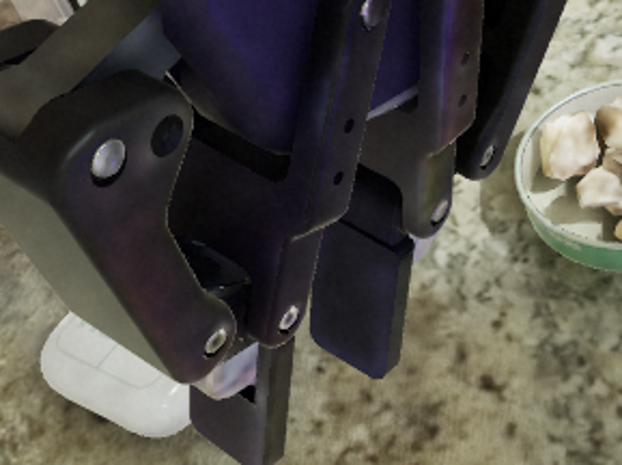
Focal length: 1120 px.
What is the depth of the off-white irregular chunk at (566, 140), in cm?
36.7
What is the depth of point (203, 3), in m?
0.143
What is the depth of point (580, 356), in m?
0.338
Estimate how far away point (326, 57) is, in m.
0.163
